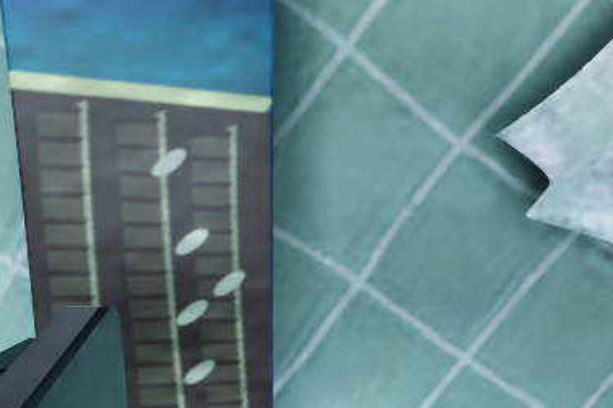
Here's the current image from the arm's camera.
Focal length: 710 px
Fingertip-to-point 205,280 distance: 4.7 cm.
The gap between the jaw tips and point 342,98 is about 8.5 cm.
